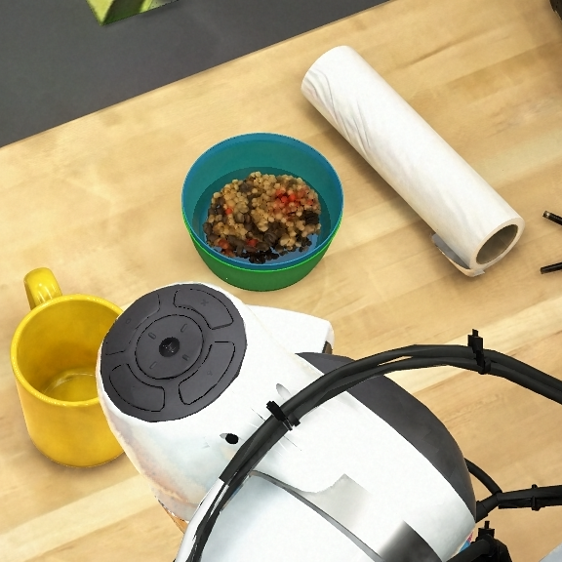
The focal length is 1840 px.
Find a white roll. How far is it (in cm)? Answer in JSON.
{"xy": [451, 192], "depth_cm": 135.0}
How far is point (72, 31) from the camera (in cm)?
278.3
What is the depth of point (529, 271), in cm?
137.4
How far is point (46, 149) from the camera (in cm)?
144.5
